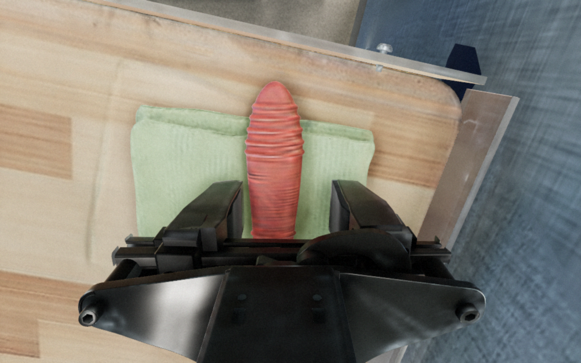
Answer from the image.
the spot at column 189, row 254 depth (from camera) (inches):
3.6
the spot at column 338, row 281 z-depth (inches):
3.1
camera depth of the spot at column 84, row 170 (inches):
6.1
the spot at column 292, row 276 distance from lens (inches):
3.0
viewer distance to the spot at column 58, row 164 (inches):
6.1
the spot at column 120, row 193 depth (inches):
6.3
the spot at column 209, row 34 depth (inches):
5.4
